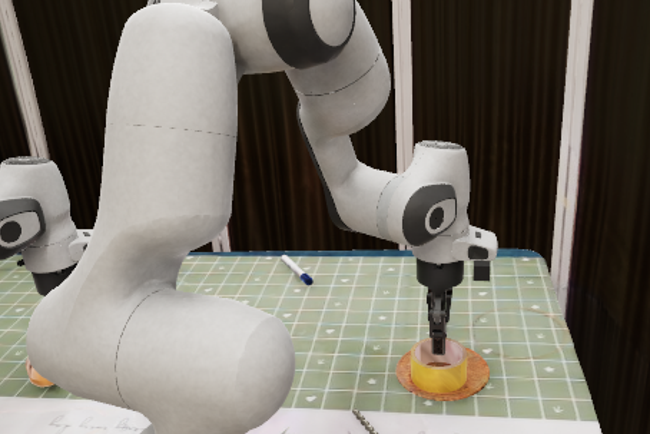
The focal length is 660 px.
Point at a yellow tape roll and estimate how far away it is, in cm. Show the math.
Location: (420, 353)
Opposite edges: (411, 365), (466, 365)
Size in the image = 466 - 411 = 55 px
Actual size ≈ 8.7 cm
Distance from the camera = focal length · actual size / size in the image = 660 · 8.7 / 55 = 104.4 cm
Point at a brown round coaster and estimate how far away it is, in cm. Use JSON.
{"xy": [477, 384], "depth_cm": 106.0}
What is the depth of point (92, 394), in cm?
56.6
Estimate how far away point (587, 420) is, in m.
0.977
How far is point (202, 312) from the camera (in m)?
0.537
